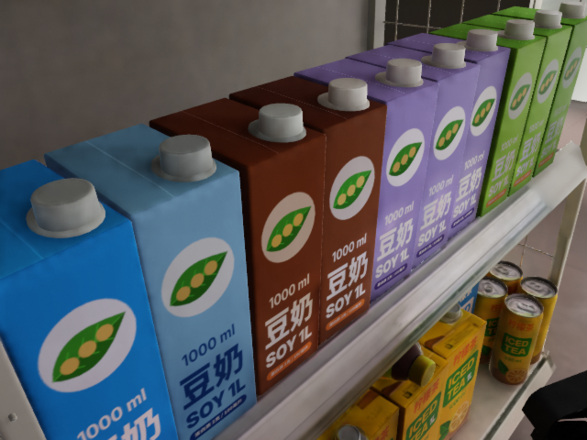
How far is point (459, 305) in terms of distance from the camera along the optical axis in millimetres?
681

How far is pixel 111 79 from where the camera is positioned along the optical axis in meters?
0.584

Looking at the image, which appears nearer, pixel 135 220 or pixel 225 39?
pixel 135 220

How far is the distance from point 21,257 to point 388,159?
0.835ft

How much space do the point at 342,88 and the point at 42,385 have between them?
23.4cm

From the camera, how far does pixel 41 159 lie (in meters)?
0.559

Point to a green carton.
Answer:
(525, 156)

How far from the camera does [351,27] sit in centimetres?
84.8

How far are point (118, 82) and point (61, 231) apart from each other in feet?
1.406

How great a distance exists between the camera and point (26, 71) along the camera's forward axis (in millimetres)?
518

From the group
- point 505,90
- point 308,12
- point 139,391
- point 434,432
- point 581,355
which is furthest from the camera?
point 581,355

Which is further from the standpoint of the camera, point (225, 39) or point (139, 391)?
point (225, 39)

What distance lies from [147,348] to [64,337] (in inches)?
1.91

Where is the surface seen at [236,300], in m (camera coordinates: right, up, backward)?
(-0.033, -0.047, -0.297)

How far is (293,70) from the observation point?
78.6cm

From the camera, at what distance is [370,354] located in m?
0.418

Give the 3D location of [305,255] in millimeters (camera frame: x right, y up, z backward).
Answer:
(8, -23, -333)

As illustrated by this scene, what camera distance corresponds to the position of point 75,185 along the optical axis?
0.220m
